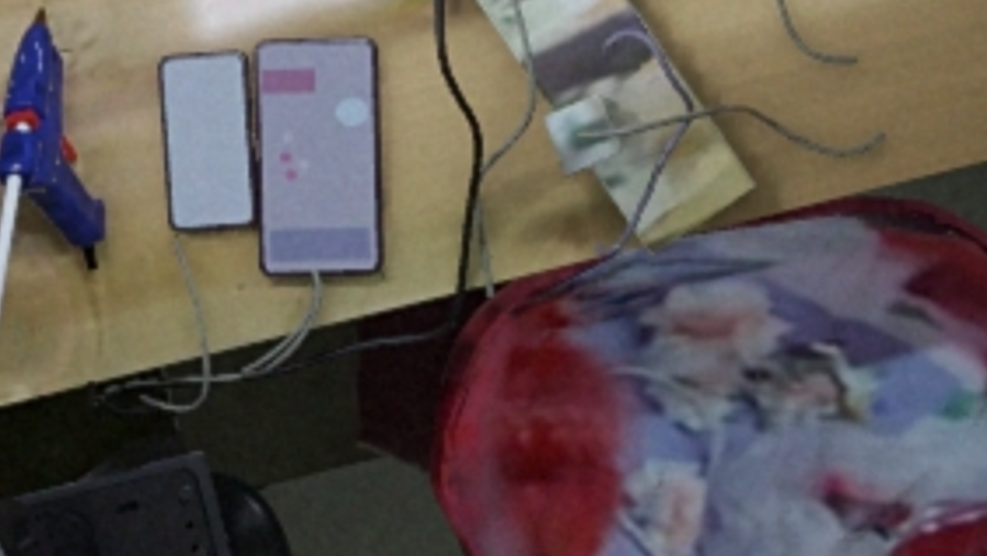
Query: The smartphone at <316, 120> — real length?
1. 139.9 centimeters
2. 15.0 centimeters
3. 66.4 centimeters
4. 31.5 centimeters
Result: 2
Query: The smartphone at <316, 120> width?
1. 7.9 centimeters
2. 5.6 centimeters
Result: 1
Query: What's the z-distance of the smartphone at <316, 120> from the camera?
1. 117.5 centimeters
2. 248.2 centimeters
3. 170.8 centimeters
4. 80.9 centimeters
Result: 1
